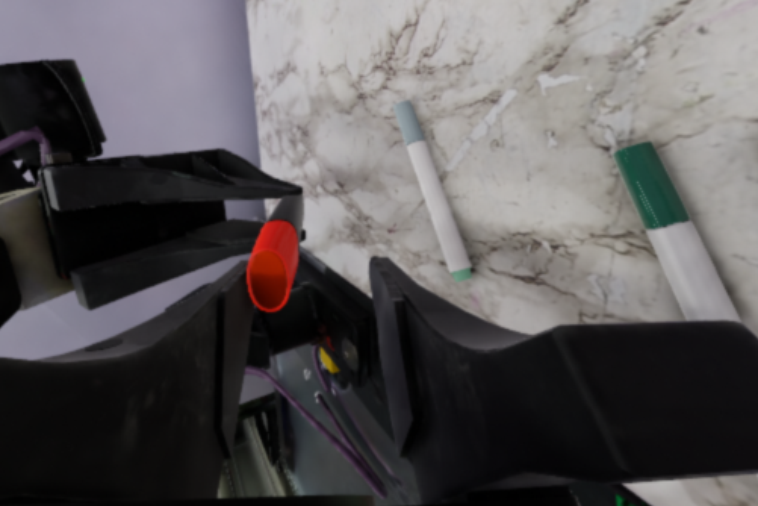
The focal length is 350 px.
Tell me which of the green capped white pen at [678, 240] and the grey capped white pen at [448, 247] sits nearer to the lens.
green capped white pen
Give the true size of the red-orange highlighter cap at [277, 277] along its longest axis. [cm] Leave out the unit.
3.8
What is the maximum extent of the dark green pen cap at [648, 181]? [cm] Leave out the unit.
3.0
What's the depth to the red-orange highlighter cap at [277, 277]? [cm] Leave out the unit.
12.7
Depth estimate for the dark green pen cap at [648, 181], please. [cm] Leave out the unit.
12.4
